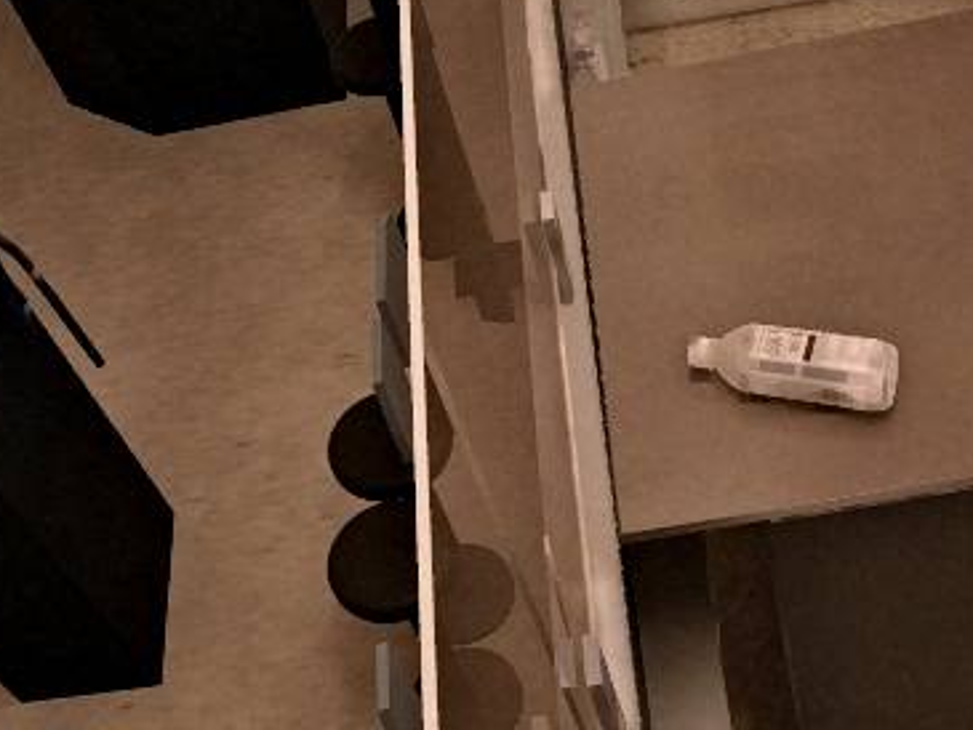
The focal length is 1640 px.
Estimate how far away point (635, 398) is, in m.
1.651
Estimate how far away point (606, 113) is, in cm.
190.5
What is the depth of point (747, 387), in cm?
160.5
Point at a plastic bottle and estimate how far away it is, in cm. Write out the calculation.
Pixel: (846, 376)
Opposite edges: (688, 349), (895, 378)
Size in pixels = √((895 - 688)² + (378 - 349)²) = 209 px
Actual size ≈ 20.5 cm
Depth = focal length · actual size / size in pixels = 1640 · 20.5 / 209 = 160.9 cm
